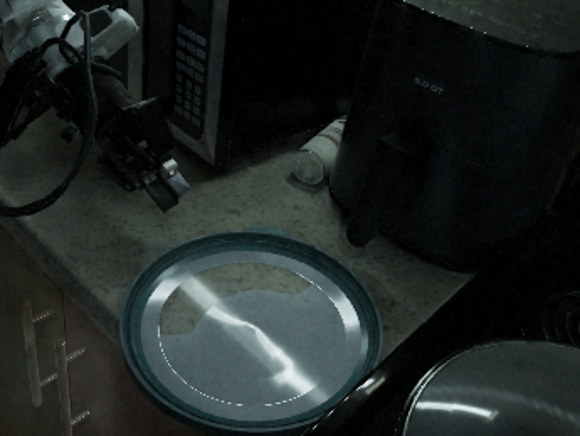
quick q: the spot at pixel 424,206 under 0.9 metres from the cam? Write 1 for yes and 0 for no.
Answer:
1
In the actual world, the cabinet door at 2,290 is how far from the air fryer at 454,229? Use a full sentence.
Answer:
The distance from the cabinet door at 2,290 to the air fryer at 454,229 is 0.69 metres.
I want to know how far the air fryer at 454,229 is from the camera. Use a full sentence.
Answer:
From the lens, the air fryer at 454,229 is about 0.68 metres away.
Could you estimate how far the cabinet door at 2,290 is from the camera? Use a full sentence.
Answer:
The scene depth at the cabinet door at 2,290 is 0.96 metres.
